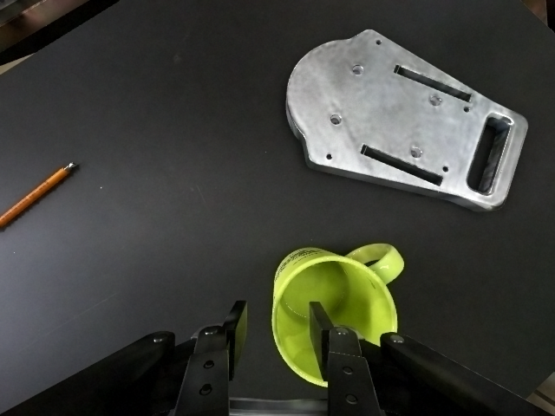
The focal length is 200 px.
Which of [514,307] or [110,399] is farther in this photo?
[514,307]

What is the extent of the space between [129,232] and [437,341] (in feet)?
1.23

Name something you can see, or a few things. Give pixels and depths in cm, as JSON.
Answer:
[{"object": "orange hex key", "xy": [60, 176], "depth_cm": 23.8}, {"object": "silver metal plate", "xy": [430, 124], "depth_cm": 23.4}]

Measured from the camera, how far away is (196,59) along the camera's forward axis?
10.41 inches

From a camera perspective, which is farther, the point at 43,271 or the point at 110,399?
the point at 43,271

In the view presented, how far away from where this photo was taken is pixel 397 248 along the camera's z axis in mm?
236

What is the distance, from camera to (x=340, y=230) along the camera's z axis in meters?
0.24

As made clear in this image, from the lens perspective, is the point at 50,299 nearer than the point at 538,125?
Yes

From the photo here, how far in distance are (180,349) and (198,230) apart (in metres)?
0.17

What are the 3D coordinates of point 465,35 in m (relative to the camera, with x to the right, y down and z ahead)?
(0.256, -0.234, 0.271)

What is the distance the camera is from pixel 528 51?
26.9 centimetres

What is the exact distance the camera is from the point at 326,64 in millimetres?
242

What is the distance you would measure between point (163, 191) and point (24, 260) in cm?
17.6

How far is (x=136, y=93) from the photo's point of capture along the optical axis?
0.847 ft

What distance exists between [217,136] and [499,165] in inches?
13.19

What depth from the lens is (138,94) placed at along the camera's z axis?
0.846 feet

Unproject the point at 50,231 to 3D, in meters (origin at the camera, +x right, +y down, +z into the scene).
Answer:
(-0.269, 0.028, 0.236)

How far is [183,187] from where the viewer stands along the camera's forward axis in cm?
24.3
